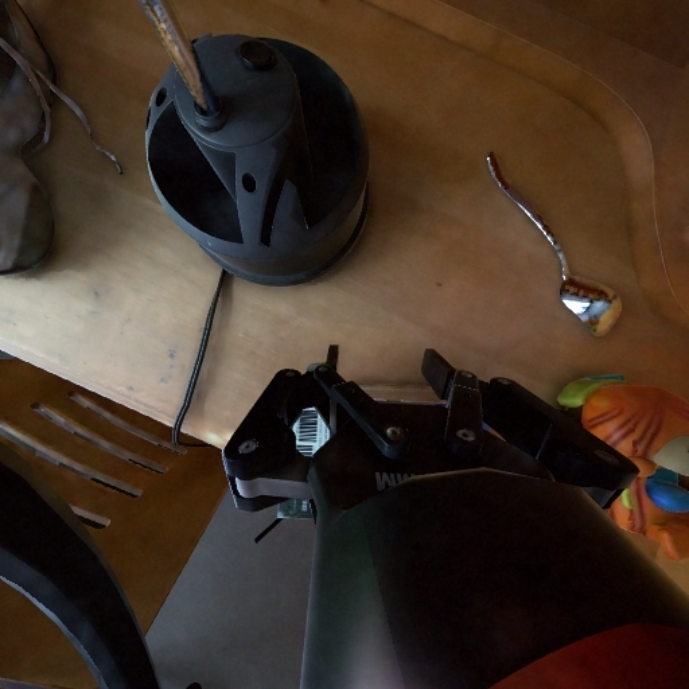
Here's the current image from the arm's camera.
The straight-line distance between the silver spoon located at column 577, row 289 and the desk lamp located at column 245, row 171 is 11.4 inches.
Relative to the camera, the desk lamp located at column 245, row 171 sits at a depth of 4.8 inches.
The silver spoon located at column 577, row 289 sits 7.7 inches from the camera.
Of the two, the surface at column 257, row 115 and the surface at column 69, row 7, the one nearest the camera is the surface at column 257, row 115.
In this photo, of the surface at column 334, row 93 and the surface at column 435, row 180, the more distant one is the surface at column 435, row 180.
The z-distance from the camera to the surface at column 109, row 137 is 8.0 inches.
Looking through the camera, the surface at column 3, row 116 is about 6.9 inches away.
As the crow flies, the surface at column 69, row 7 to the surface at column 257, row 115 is 12.3 inches.
